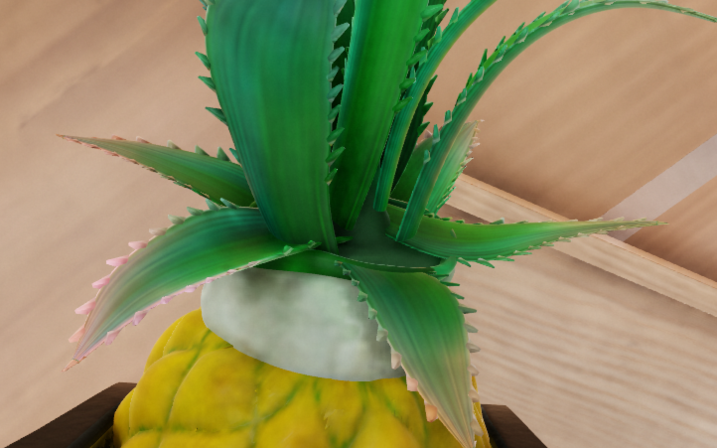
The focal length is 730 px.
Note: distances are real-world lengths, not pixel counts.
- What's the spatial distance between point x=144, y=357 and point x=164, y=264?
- 170 mm
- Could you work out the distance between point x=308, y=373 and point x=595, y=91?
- 167 mm
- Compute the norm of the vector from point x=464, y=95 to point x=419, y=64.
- 9 mm
